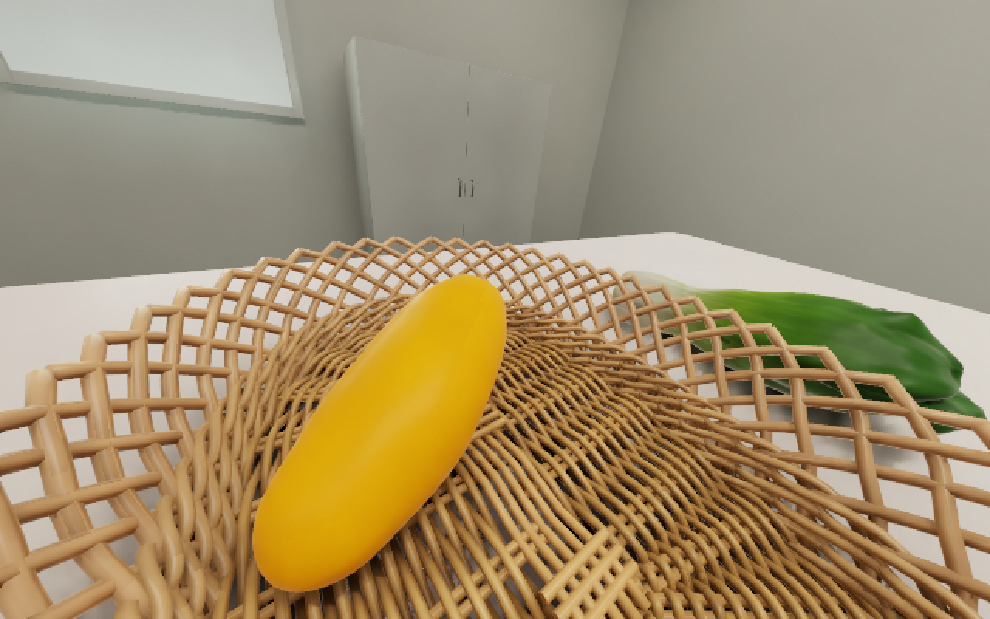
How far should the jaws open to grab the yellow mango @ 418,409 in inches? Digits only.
1.7
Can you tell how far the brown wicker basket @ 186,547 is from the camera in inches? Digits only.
3.0
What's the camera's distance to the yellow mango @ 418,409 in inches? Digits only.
3.3
